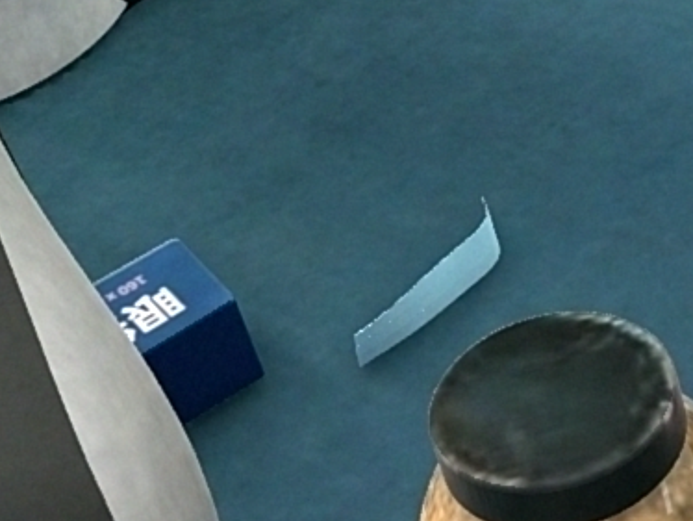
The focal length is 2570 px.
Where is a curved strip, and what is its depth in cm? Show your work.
Pixel: (440, 293)
Edges: (363, 365), (492, 227)
Size in pixels = √((492 - 363)² + (365 - 227)²) = 189 px
True size ≈ 6.3 cm
Depth = focal length × true size / size in pixels = 2570 × 6.3 / 189 = 85.7 cm
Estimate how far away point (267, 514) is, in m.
0.781
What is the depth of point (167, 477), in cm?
36.4
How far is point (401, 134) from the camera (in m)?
0.909
